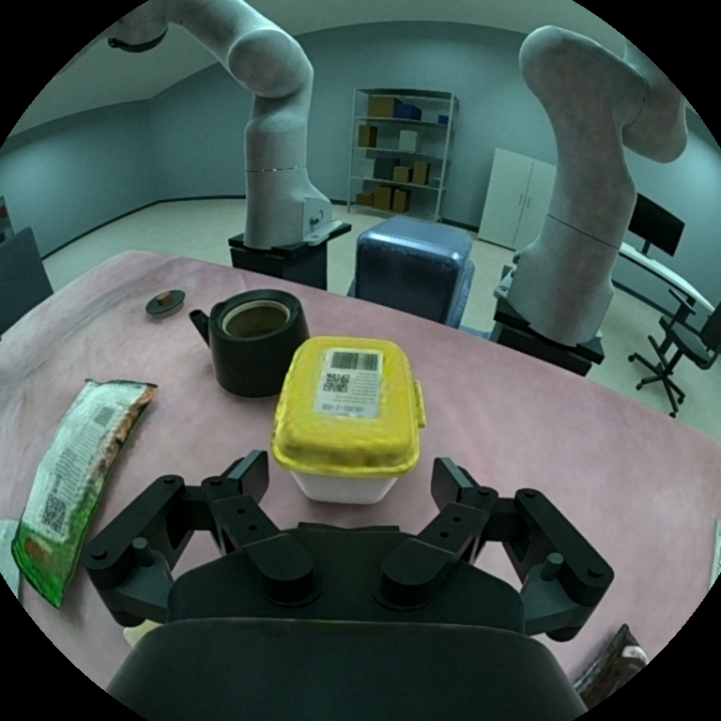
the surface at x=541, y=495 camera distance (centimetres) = 8.7
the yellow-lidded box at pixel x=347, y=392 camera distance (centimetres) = 14.0
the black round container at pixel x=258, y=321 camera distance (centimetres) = 28.3
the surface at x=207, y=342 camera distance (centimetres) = 23.7
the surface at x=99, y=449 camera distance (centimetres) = 14.5
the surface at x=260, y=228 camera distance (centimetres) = 44.5
